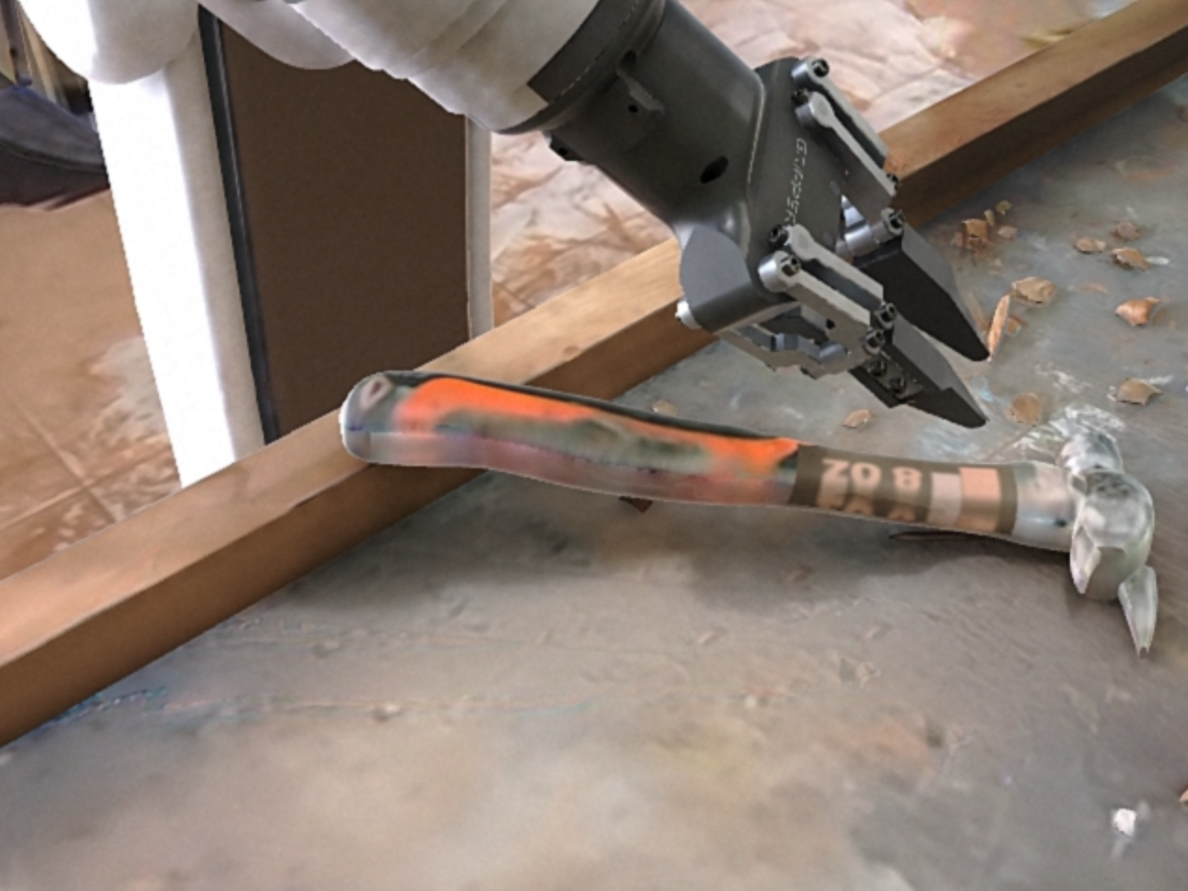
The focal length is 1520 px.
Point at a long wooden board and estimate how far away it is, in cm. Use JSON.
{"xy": [277, 513], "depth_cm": 53.7}
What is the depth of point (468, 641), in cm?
52.9
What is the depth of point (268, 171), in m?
0.829
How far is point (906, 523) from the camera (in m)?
0.538
